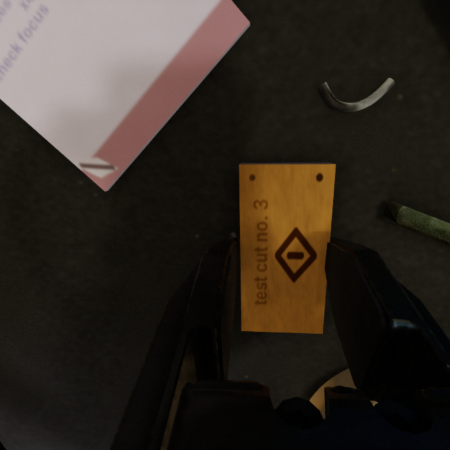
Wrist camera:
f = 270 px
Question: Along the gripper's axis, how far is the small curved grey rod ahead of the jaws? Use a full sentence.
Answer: Moving straight along its axis, the tool tip reaches the level of the small curved grey rod after 17 mm.

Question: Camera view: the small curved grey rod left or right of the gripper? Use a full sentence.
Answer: Relative to my fingers, the small curved grey rod is on my right.

